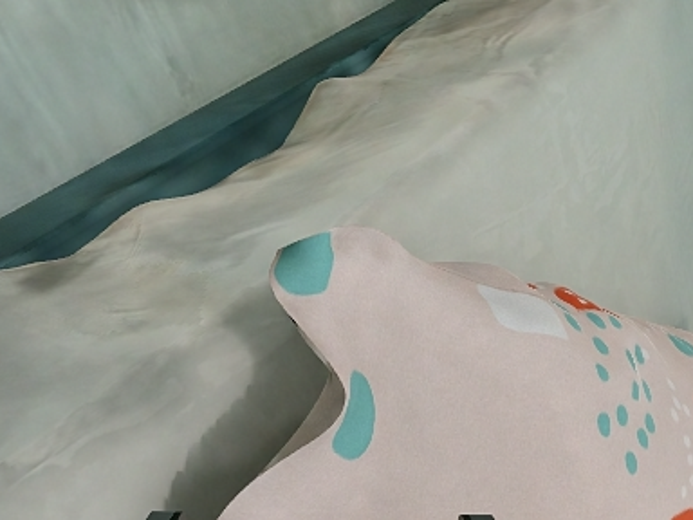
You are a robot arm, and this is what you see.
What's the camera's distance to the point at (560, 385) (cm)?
33.1 cm

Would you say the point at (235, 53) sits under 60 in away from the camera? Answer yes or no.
yes

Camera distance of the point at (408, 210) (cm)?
43.6 cm

